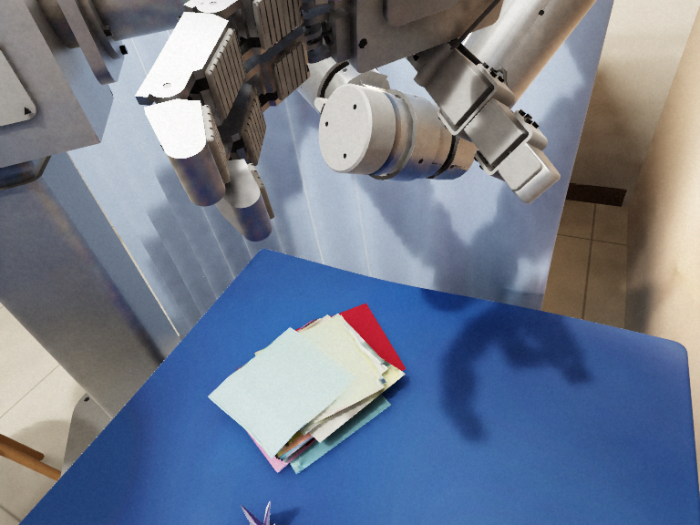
| farther item, the pale mint paper square near (x=283, y=391) vs the surface at (x=285, y=114) | The surface at (x=285, y=114). |
| additional distance the surface at (x=665, y=303) beyond the surface at (x=610, y=9) | 0.614 meters. |
| the surface at (x=692, y=18) camera range | 1.487 meters. |
| the surface at (x=395, y=147) range from camera | 0.362 meters. |
| estimated depth of the surface at (x=158, y=35) | 0.745 meters. |
| the surface at (x=208, y=204) observed depth | 0.146 meters. |
